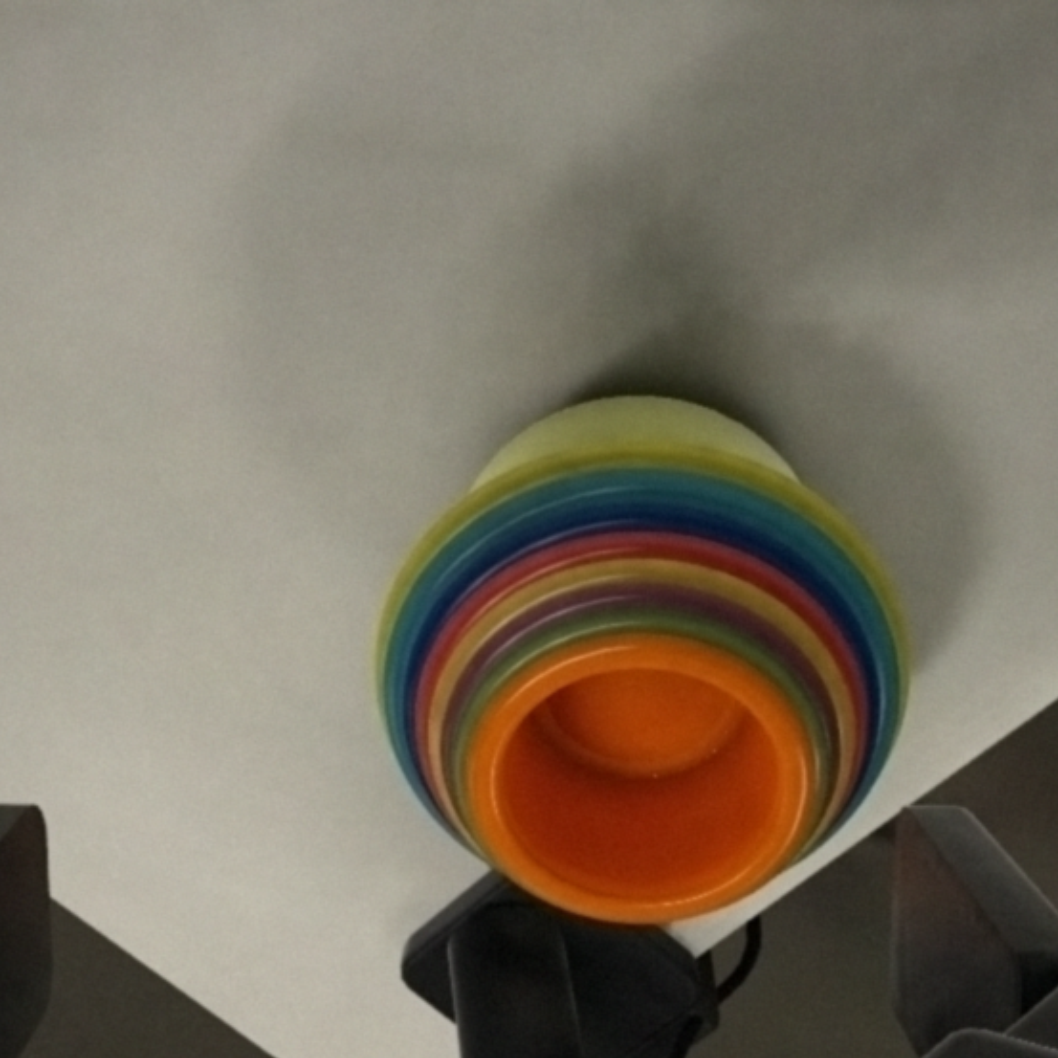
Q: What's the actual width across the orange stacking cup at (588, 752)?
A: I'd estimate 5.0 centimeters.
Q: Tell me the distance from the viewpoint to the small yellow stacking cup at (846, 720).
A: 22.4 centimeters.
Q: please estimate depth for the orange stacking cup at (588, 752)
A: About 25.2 centimeters from the camera.
